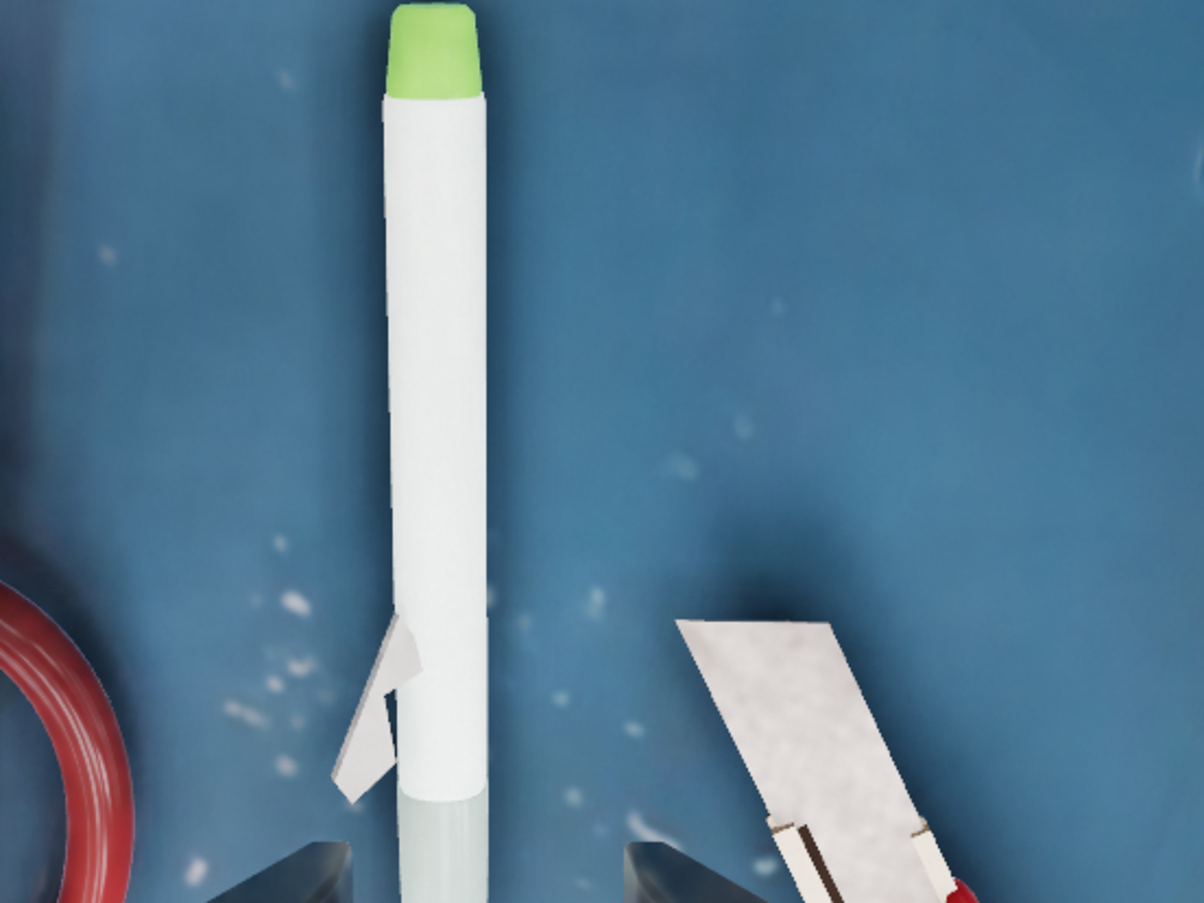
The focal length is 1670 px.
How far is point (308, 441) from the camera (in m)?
0.206
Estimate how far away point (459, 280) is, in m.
0.189
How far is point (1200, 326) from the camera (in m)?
0.202
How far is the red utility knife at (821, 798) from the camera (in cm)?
20.7
